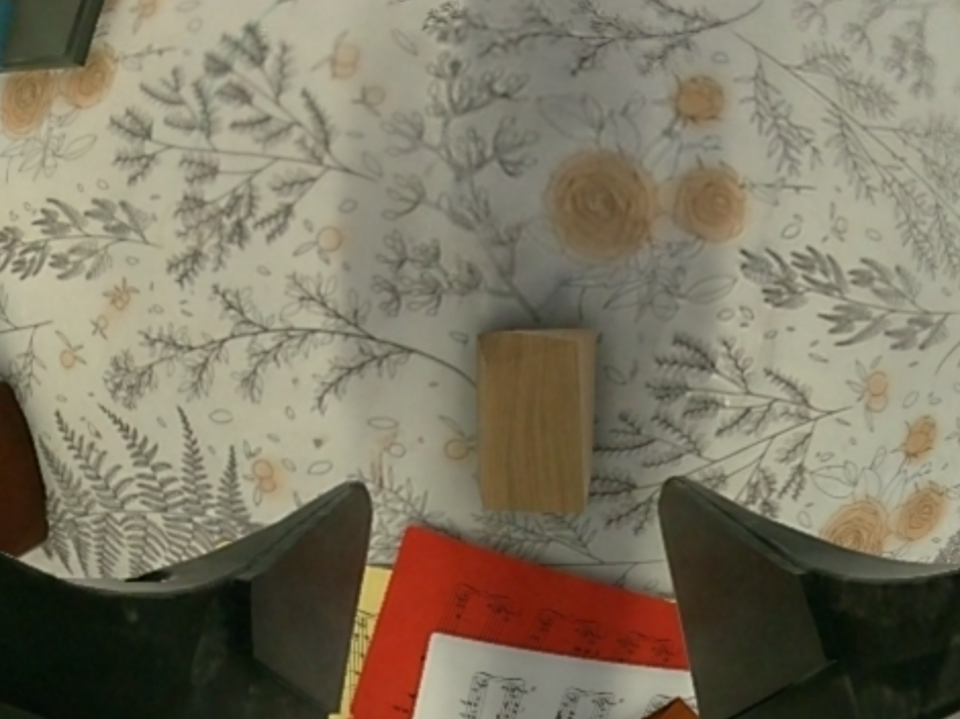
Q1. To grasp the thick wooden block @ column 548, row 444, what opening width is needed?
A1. 4.0 cm, roughly.

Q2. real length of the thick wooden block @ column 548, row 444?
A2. Around 6.2 cm, longest side.

